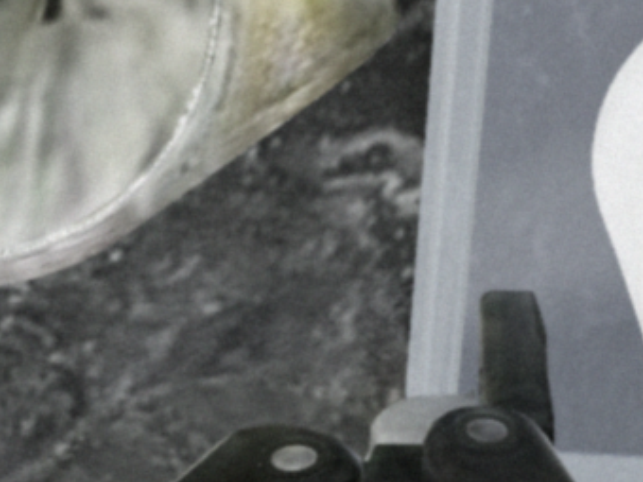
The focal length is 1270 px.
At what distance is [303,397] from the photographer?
326mm

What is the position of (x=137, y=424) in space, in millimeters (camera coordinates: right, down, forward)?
(-46, 46, 332)

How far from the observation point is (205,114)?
217 millimetres

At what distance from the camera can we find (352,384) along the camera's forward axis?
32.3 cm

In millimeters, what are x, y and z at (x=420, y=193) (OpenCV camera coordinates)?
(24, -11, 305)

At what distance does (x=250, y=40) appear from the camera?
0.212 m

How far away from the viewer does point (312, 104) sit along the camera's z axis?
30.0cm

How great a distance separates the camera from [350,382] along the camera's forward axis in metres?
0.323

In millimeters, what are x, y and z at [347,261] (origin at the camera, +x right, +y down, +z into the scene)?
(6, 5, 312)

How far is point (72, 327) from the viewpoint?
1.066 feet

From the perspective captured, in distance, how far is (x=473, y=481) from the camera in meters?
0.115

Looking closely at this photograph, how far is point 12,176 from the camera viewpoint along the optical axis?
0.242 meters
